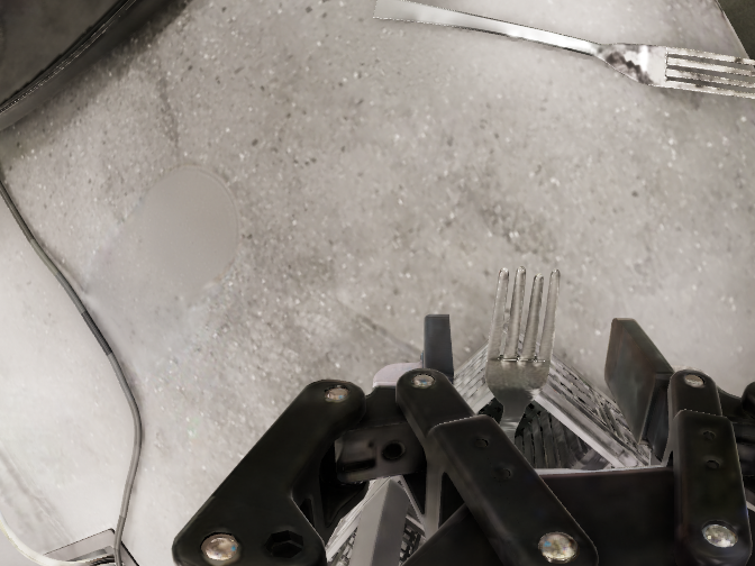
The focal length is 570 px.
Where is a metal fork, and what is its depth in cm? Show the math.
Pixel: (521, 385)
Edges: (487, 349), (551, 358)
Span in pixels = sqrt((551 - 487)^2 + (358 - 349)^2) = 65 px
Real span: about 2.0 cm
Distance from the camera = focal length * real span / span in pixels = 570 * 2.0 / 65 = 17.5 cm
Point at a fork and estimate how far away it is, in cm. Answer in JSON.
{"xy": [647, 60], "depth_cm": 27.6}
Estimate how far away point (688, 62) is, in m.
0.264
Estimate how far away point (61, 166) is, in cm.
34.5
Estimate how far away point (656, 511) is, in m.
0.087
